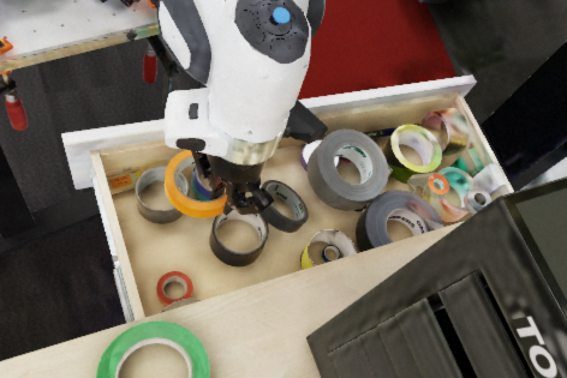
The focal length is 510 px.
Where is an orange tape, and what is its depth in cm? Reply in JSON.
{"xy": [203, 210], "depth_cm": 71.9}
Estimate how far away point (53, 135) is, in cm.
157.5
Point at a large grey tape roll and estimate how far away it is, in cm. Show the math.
Pixel: (372, 179)
Opposite edges: (319, 198), (374, 142)
Apparent span = sqrt((374 - 319)^2 + (198 - 142)^2) = 78 px
Actual span: about 14.8 cm
Distance = focal length * actual span / apparent span = 510 * 14.8 / 78 = 96.8 cm
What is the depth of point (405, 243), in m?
0.77
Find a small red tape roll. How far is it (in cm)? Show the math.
Pixel: (184, 279)
Opposite edges: (156, 293), (192, 281)
Apparent span = sqrt((192 - 156)^2 + (293 - 281)^2) = 38 px
Actual span: about 5.4 cm
Distance = focal length * actual span / apparent span = 510 * 5.4 / 38 = 72.5 cm
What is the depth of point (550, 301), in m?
0.28
